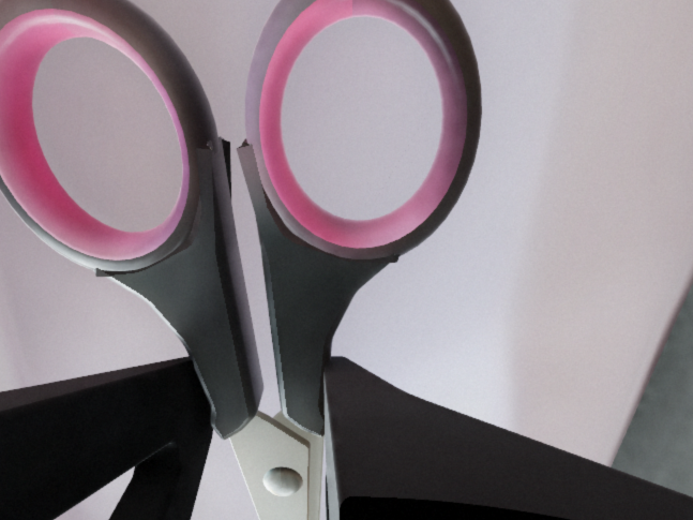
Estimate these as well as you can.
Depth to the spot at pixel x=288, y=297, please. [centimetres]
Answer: 5.8
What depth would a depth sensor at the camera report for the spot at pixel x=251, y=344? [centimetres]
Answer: 6.5
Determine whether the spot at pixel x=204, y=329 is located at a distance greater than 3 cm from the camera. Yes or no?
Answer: yes
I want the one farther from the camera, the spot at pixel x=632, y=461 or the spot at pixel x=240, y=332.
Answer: spot at pixel x=632, y=461
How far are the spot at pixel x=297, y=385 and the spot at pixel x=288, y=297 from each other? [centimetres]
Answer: 1.5
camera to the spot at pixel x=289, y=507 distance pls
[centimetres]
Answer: 7.7
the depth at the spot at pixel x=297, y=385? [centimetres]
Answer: 6.3
